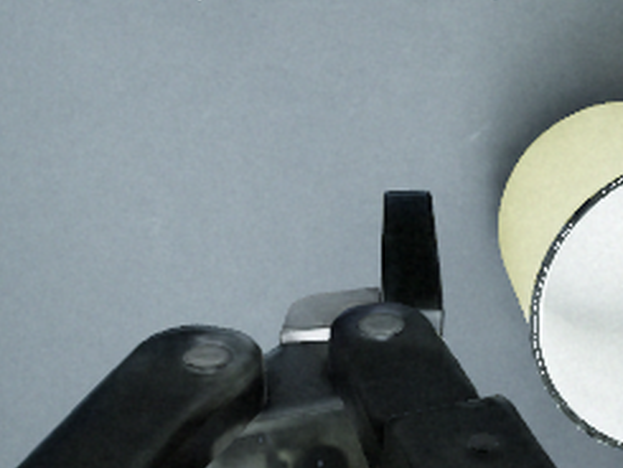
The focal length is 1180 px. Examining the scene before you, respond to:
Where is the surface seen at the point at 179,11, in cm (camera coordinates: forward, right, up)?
(38.4, -4.2, 7.2)

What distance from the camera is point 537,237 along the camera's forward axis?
1.139ft

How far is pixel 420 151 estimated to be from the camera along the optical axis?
40.3cm

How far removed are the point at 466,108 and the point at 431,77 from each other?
1.6 cm

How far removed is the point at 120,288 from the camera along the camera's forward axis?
0.417 metres

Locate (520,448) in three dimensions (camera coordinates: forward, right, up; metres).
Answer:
(0.099, 0.018, -0.018)

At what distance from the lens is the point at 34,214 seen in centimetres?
40.6

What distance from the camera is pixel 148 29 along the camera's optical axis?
38.6cm

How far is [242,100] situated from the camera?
0.395m

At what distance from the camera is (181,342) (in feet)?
0.411

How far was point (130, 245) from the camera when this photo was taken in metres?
0.411

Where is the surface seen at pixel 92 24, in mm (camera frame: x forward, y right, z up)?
(384, -70, 68)

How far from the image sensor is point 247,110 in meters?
0.396
